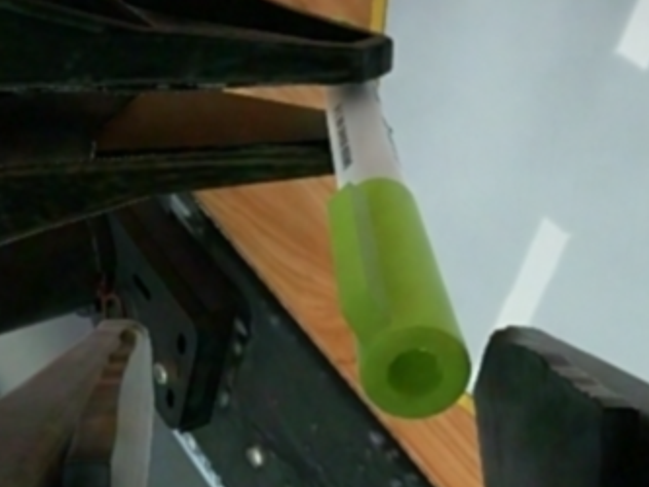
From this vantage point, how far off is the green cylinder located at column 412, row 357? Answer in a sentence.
The green cylinder located at column 412, row 357 is at a depth of 114 millimetres.
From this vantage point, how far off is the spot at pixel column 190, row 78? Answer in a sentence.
The spot at pixel column 190, row 78 is at a depth of 177 millimetres.
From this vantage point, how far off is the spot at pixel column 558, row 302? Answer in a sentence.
The spot at pixel column 558, row 302 is at a depth of 318 millimetres.
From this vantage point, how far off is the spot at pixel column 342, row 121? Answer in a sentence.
The spot at pixel column 342, row 121 is at a depth of 174 millimetres.
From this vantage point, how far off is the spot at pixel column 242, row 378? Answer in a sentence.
The spot at pixel column 242, row 378 is at a depth of 486 millimetres.
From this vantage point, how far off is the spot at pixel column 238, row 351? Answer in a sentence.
The spot at pixel column 238, row 351 is at a depth of 483 millimetres.
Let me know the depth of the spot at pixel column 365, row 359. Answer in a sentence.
From the viewpoint of this photo, the spot at pixel column 365, row 359 is 111 millimetres away.
